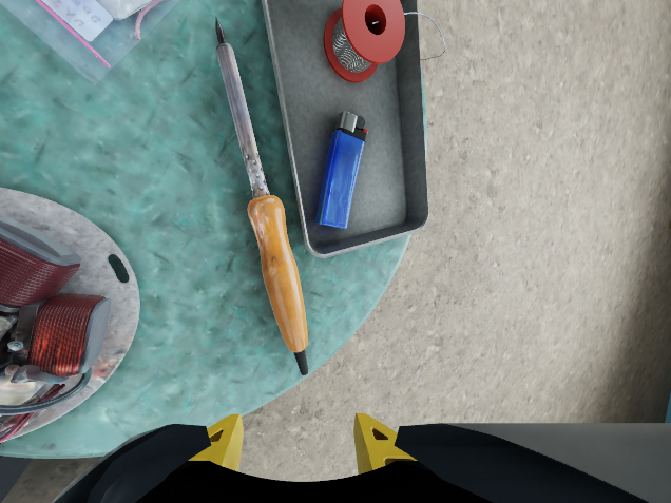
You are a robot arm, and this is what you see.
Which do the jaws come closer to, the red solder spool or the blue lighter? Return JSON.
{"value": "blue lighter"}

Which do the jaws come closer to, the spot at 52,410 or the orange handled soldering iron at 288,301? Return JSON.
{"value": "orange handled soldering iron"}

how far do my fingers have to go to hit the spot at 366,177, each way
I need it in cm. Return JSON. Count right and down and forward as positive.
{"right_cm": 5.3, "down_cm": -8.0, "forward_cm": 13.7}

